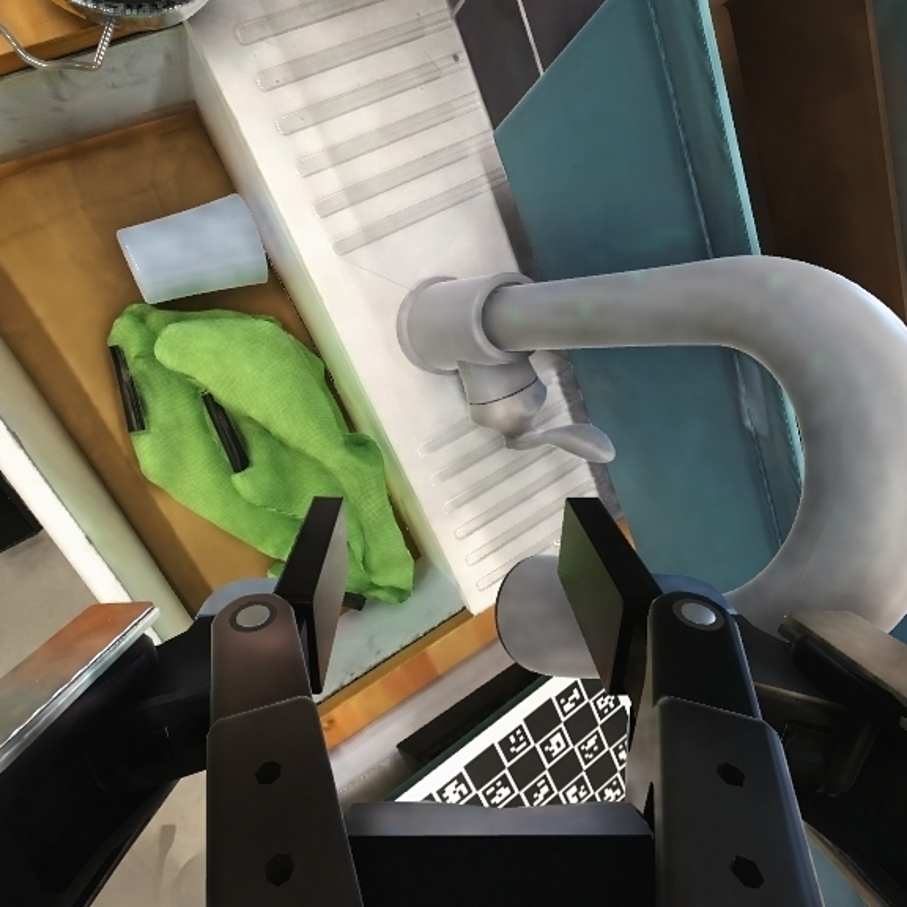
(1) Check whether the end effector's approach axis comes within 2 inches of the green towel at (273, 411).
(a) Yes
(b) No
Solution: (b)
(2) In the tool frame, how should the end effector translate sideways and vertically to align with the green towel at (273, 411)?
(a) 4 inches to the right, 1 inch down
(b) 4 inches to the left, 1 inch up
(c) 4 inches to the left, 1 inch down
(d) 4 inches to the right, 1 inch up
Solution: (c)
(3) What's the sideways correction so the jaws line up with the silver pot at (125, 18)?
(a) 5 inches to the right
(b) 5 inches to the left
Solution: (b)
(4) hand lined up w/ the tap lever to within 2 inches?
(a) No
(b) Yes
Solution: (b)
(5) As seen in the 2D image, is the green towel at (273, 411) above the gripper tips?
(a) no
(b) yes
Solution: (b)
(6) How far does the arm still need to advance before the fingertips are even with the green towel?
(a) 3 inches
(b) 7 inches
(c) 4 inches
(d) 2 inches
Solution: (b)
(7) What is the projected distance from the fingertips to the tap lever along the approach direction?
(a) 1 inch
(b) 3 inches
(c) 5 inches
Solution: (c)
